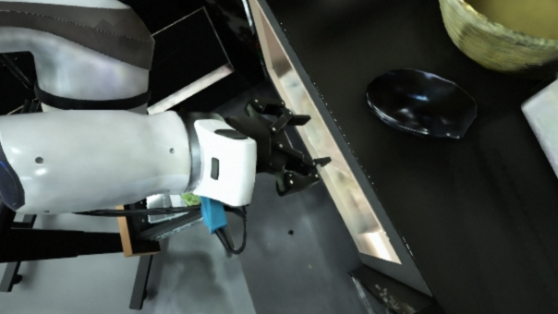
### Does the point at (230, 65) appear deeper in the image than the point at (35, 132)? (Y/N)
Y

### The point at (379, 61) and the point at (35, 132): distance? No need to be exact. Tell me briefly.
Somewhere around 28 cm.

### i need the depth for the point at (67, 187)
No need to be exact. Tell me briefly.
20 cm or so.

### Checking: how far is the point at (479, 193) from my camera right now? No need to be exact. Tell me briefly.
Somewhere near 21 cm.

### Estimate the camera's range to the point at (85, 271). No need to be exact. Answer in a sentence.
It's about 141 cm away.

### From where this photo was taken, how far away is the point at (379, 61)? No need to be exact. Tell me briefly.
Around 25 cm.

